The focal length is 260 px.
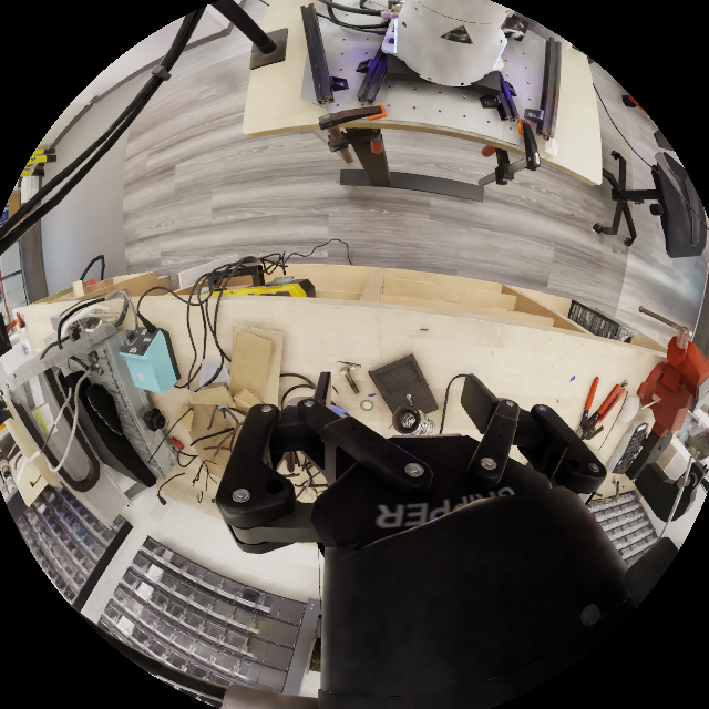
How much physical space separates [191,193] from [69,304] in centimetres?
103.9

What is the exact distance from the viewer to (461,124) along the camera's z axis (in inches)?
10.64

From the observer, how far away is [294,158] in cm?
106.1

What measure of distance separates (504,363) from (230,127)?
1.740 meters

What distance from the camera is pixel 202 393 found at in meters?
0.493

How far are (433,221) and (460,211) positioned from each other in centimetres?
14.9

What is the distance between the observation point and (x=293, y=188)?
1.136 meters

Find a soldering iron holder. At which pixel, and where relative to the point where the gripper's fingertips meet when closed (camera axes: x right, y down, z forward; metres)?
[410, 394], offset (0.071, 0.055, 0.279)

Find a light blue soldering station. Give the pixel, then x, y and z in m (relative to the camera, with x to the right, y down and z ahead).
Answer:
(141,343), at (-0.470, -0.023, 0.442)

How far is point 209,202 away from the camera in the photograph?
119.8 centimetres

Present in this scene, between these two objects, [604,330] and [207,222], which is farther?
[207,222]

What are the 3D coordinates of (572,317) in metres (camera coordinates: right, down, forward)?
(1.130, -0.193, 1.018)

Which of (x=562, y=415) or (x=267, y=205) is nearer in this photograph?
(x=562, y=415)

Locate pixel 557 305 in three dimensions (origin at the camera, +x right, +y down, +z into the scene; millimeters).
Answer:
(1052, -255, 1051)

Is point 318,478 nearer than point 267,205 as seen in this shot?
Yes

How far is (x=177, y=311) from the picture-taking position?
46.8 cm

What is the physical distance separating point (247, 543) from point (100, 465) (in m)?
0.938

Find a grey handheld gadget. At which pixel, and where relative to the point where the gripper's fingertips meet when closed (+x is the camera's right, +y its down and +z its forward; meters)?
(623, 451), offset (0.749, 0.264, 0.257)

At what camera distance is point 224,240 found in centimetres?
129.8

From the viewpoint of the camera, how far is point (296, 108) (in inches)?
11.42
